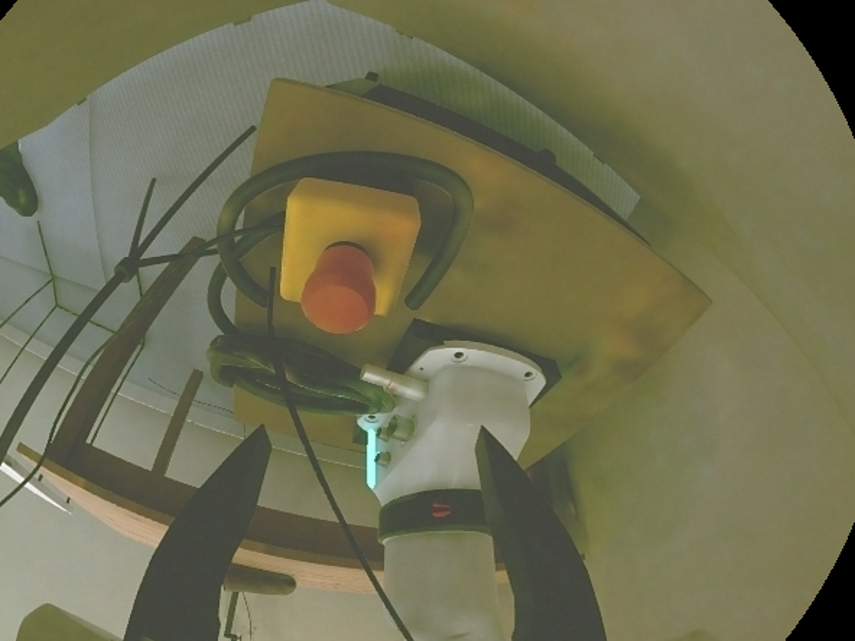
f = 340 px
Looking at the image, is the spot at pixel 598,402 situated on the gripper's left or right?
Right.
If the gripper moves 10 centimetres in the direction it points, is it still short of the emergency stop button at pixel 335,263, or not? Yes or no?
No.
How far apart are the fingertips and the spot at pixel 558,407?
37.1 centimetres.
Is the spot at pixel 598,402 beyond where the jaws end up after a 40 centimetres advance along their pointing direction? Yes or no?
No.
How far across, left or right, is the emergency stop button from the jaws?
Left by 1.7 centimetres.
